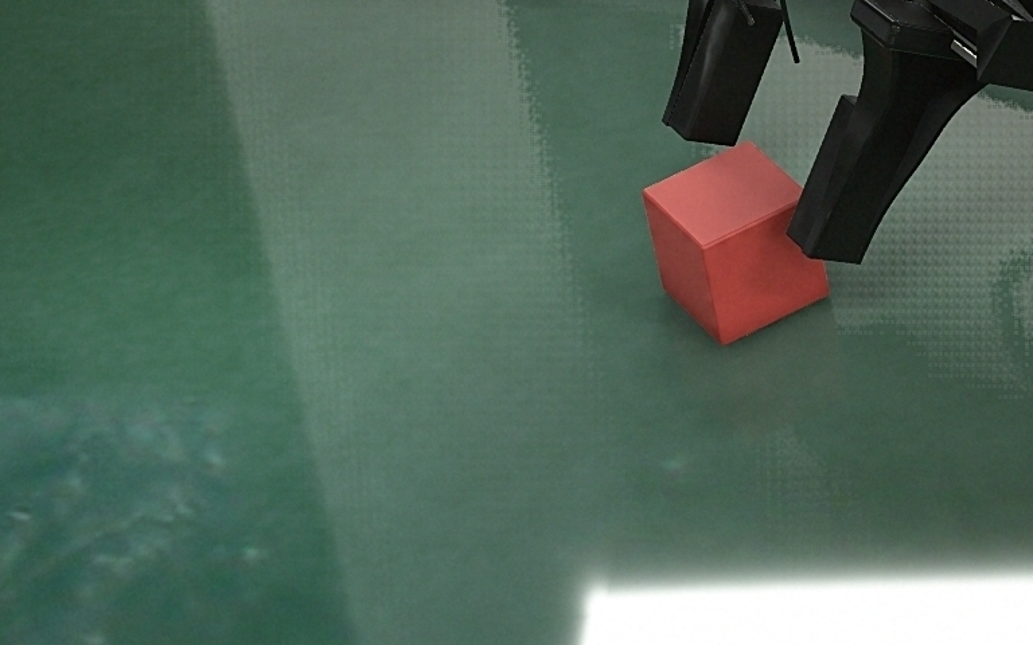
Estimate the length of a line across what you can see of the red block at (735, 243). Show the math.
Real span ≈ 4.9 cm
Opposite edges: (697, 163), (772, 322)
Span in pixels = √((772 - 697)² + (322 - 163)²) = 176 px
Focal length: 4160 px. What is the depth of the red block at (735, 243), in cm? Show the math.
Depth = focal length · real span / span in pixels = 4160 · 4.9 / 176 = 115.8 cm
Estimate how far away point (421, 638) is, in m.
1.081
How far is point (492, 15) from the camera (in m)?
1.306
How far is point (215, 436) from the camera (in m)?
1.165
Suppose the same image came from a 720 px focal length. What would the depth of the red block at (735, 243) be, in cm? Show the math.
Depth = focal length · real span / span in pixels = 720 · 4.9 / 176 = 20.0 cm
